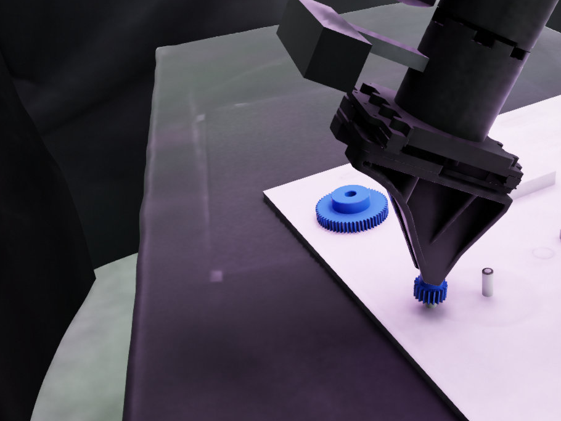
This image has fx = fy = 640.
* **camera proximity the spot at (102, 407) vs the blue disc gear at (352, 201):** The blue disc gear at (352, 201).
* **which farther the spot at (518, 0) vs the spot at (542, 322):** The spot at (542, 322).
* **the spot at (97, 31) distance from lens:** 172 centimeters.
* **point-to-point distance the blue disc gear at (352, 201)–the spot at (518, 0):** 25 centimeters.
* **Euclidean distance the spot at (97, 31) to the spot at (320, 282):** 143 centimeters.
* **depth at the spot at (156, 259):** 54 centimeters.
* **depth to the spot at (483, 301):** 43 centimeters.
